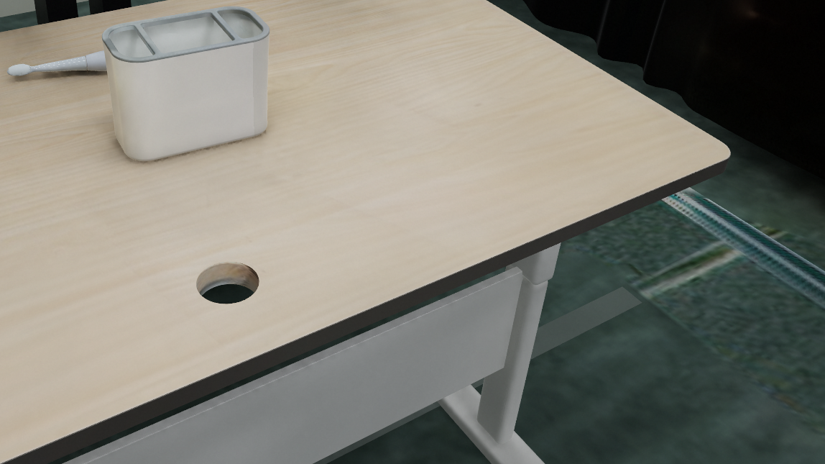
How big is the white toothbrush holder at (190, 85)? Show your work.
Physical span ≈ 14.8 cm
Edge pixels: (110, 96), (267, 70)
Apparent span = √((267 − 110)² + (96 − 70)²) = 159 px
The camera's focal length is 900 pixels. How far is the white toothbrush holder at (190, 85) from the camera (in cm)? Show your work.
Depth = focal length × physical span ÷ apparent span = 900 × 14.8 ÷ 159 = 83.8 cm
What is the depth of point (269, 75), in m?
1.012
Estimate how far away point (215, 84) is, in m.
0.845
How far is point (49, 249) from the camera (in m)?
0.746
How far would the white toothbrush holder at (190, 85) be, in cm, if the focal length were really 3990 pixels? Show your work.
Depth = focal length × physical span ÷ apparent span = 3990 × 14.8 ÷ 159 = 371.4 cm
